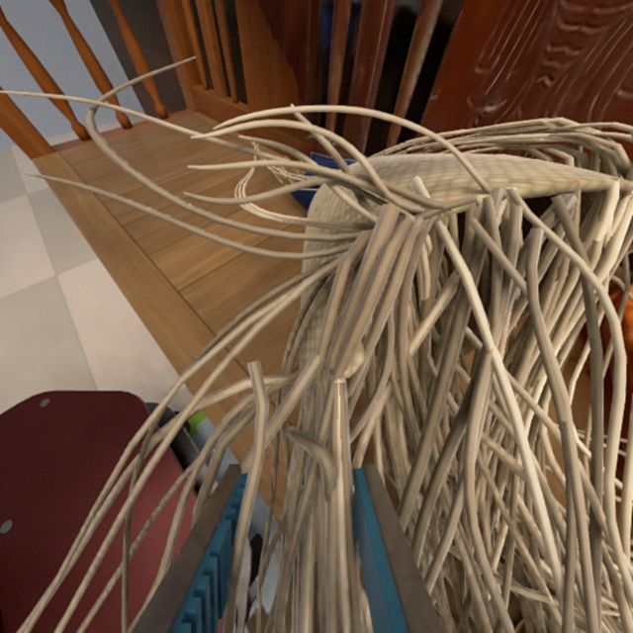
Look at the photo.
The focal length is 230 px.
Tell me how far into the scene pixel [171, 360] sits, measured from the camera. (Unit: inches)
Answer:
~11.9in
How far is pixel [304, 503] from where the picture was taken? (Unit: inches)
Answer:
~3.1in
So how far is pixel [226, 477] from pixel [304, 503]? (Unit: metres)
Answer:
~0.029m
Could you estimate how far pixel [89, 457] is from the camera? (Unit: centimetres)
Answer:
~32.6cm
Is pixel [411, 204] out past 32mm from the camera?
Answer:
Yes
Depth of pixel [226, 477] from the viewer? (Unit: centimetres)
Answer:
~8.3cm
